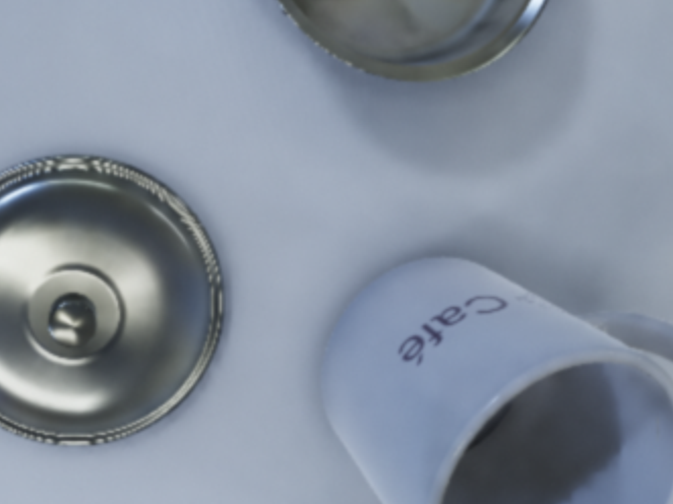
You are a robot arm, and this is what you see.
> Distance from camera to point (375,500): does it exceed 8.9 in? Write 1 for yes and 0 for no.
1
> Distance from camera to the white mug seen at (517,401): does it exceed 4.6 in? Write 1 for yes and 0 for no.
1
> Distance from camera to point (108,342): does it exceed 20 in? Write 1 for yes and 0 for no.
0
